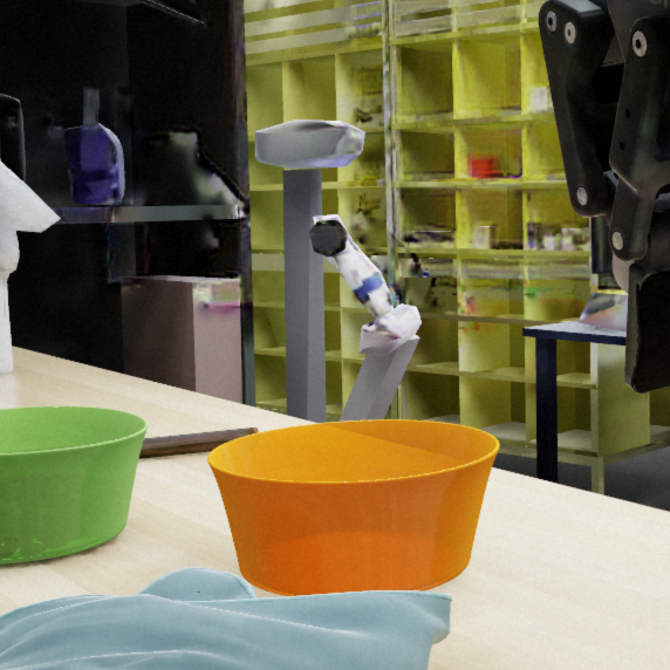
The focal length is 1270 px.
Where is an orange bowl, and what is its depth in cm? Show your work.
Position in the image: (307, 510)
Endpoints: (226, 512), (482, 502)
Span in the image = √((482 − 226)² + (512 − 502)²) = 256 px
Real span ≈ 9.8 cm
Depth = focal length × real span / span in the image = 1270 × 9.8 / 256 = 48.6 cm
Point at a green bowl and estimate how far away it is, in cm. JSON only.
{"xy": [39, 482], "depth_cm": 51.8}
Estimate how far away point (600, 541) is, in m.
0.553
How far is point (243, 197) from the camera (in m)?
2.161
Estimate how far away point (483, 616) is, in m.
0.458
